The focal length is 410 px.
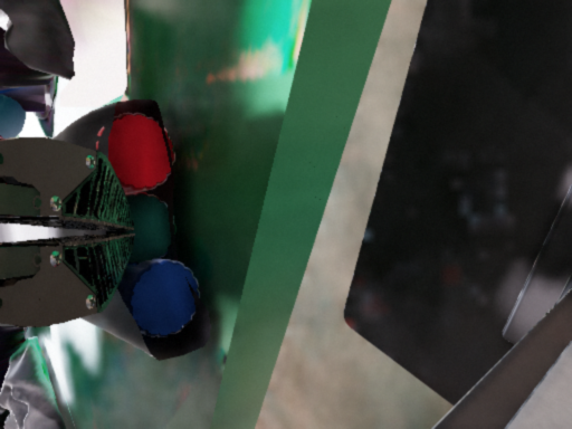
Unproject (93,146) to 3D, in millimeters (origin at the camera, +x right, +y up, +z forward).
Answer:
(-87, 30, 183)

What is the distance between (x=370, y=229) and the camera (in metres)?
0.69

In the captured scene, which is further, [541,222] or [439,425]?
[541,222]

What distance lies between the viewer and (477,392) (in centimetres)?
15.4

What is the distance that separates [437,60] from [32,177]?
56.2cm

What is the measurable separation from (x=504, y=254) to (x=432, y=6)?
0.35m

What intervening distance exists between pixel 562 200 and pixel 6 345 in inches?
33.05

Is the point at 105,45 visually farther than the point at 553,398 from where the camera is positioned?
Yes

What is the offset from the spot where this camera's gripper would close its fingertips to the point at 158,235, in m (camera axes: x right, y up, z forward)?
(0.012, -0.002, 0.012)

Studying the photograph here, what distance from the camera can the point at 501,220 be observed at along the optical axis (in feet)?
1.74

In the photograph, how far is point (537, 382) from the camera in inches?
6.45

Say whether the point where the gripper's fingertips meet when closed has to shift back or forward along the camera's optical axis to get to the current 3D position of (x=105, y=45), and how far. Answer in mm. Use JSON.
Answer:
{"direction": "forward", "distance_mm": 26}

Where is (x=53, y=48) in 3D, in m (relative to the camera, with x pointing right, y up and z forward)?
(-0.125, 0.089, 0.218)

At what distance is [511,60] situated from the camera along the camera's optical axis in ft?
1.62

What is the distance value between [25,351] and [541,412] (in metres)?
0.63

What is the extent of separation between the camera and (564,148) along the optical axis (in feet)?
1.53

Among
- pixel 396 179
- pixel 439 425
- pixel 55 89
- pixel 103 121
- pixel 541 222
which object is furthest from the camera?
pixel 396 179

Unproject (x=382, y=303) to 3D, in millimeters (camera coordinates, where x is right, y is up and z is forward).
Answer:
(164, -151, 692)

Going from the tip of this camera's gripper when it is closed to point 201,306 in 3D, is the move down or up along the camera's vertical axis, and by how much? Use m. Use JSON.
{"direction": "down", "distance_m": 0.037}

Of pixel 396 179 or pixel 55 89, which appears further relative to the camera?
pixel 396 179

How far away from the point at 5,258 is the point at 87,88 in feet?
0.50

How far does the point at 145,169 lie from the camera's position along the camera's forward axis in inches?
7.59

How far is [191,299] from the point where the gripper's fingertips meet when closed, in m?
0.05

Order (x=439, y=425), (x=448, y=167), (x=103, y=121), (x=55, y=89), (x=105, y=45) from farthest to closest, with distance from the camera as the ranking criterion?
(x=448, y=167) → (x=55, y=89) → (x=105, y=45) → (x=103, y=121) → (x=439, y=425)

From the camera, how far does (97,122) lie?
0.609 ft

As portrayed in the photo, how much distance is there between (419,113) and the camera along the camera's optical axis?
59.0 centimetres

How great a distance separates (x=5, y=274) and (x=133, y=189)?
91 mm
